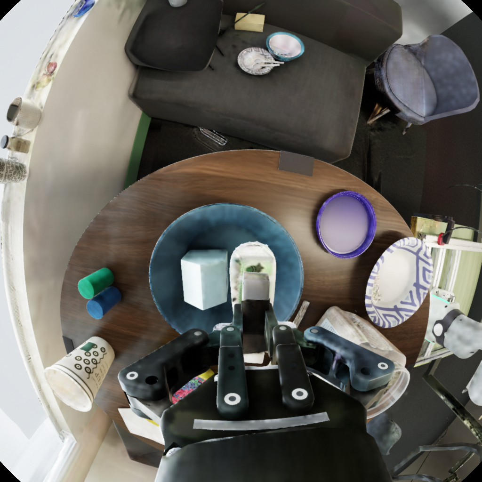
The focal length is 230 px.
fingertip closer (the patterned paper bowl at column 401, row 268 or the toy carton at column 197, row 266) - the toy carton
the paper cup at column 76, row 382 L/R of the jaws - left
TCP to the paper cup at column 76, row 382 along tool axis - 0.8 cm
